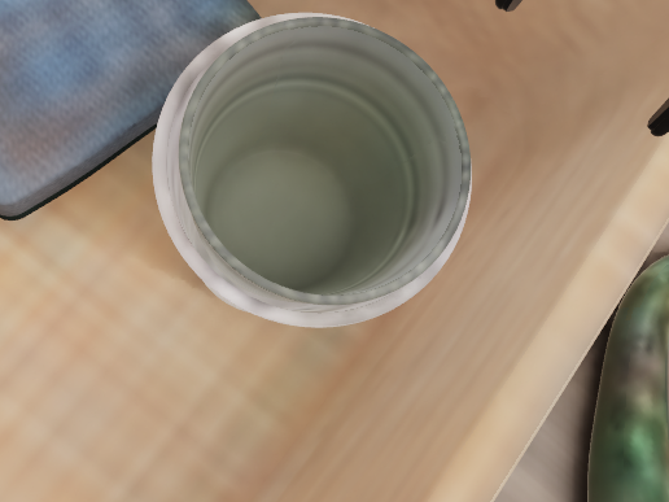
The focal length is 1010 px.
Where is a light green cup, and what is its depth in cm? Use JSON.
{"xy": [368, 175], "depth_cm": 32.7}
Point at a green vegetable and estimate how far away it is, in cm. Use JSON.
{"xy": [648, 304], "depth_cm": 37.5}
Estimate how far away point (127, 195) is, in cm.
36.0
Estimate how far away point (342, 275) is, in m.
0.319
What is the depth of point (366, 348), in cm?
35.5
